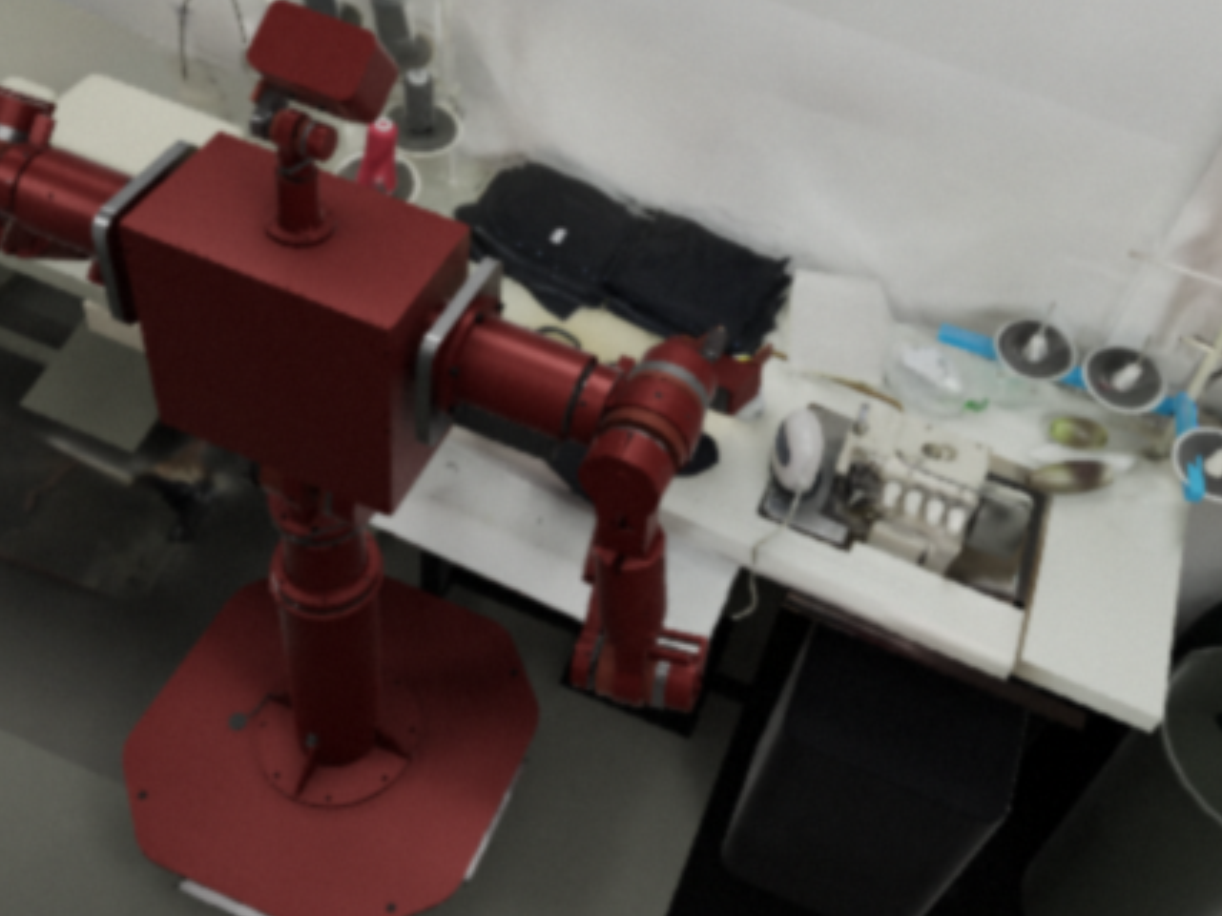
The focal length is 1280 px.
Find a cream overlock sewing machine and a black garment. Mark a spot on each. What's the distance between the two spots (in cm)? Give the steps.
Cream overlock sewing machine: pixel (931, 465), depth ≈ 174.5 cm
Black garment: pixel (576, 201), depth ≈ 206.6 cm
Offset across the image ≈ 64.5 cm
Depth offset = 206.6 - 174.5 = 32.1 cm
Distance = sqrt(offset across the image^2 + depth offset^2) = sqrt(64.5^2 + 32.1^2) = 72.0 cm
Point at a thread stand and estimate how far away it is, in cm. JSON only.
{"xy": [1034, 359], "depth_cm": 190.6}
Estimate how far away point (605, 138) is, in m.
2.101
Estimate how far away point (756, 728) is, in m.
2.410
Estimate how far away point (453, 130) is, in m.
1.959
